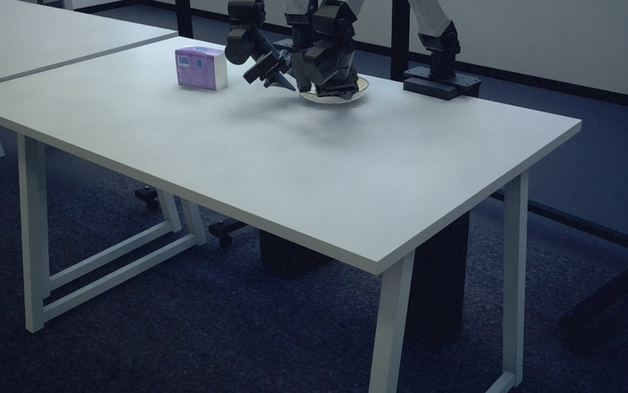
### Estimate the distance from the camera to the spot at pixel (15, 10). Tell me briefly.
Estimated at 2.93 m.

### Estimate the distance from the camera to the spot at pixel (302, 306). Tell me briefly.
Estimated at 2.39 m.

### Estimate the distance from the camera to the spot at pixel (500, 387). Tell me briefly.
Estimated at 1.94 m.

